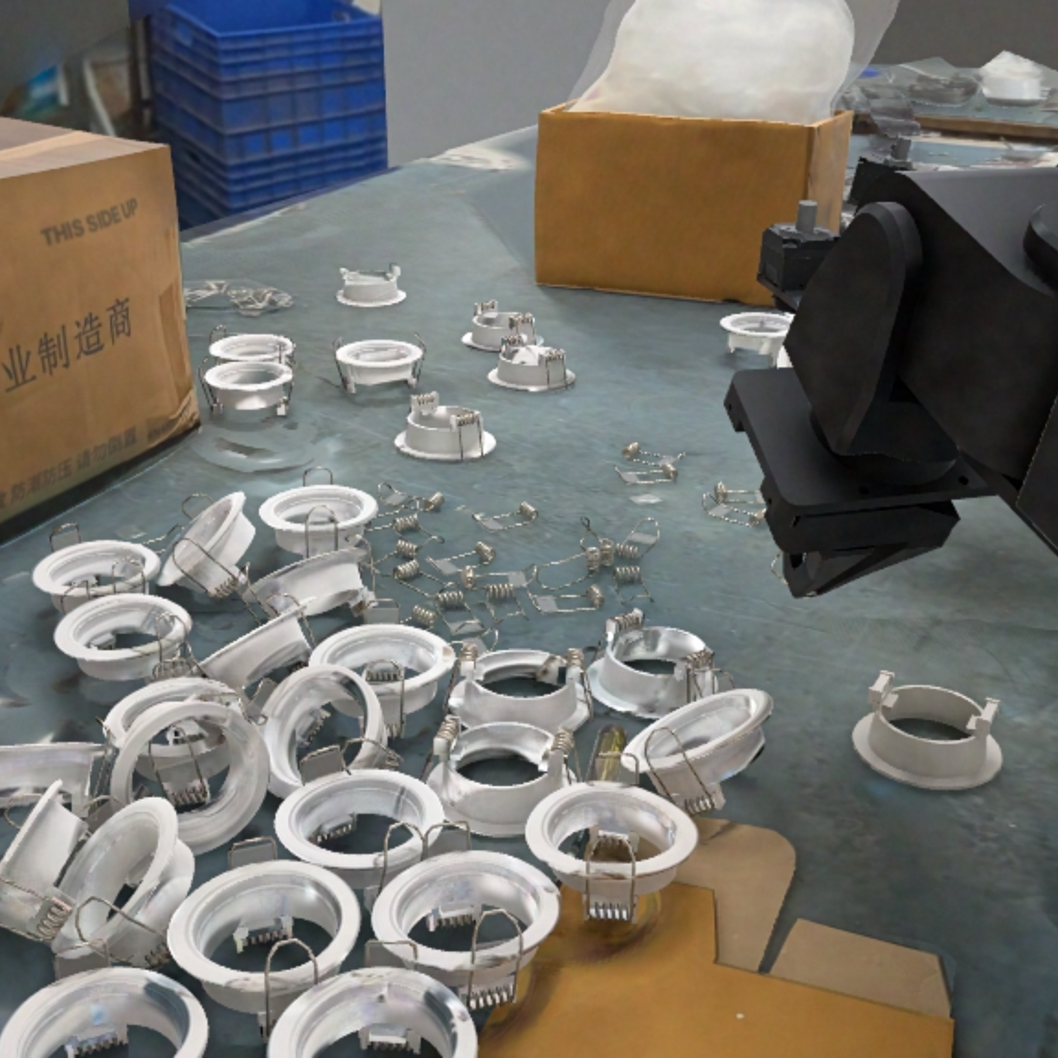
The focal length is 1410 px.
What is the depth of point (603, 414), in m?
0.977
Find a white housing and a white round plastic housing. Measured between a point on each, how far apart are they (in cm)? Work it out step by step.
White housing: at (535, 742), depth: about 58.1 cm
White round plastic housing: at (878, 746), depth: about 59.1 cm
Difference across the image: about 14.4 cm
Depth difference = 59.1 - 58.1 = 1.0 cm
Distance = sqrt(difference across the image^2 + depth difference^2) = sqrt(14.4^2 + 1.0^2) = 14.4 cm
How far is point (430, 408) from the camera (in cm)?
92.6
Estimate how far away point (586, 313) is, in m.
1.204
